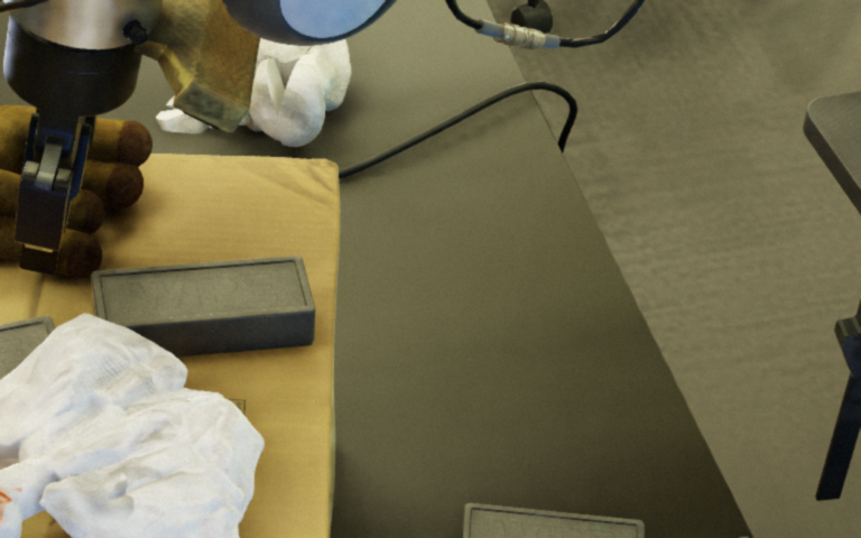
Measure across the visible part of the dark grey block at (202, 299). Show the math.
Physical size ≈ 5.6 cm
Endpoints: (200, 262), (207, 354)
Apparent size = √((207 − 200)² + (354 − 262)²) = 92 px
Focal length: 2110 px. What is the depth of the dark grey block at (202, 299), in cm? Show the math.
Depth = focal length × physical size / apparent size = 2110 × 5.6 / 92 = 128.4 cm
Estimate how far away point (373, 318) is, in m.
1.644
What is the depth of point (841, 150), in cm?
156.6
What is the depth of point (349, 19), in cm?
107.1
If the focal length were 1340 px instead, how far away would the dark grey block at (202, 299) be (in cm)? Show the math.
Depth = focal length × physical size / apparent size = 1340 × 5.6 / 92 = 81.6 cm
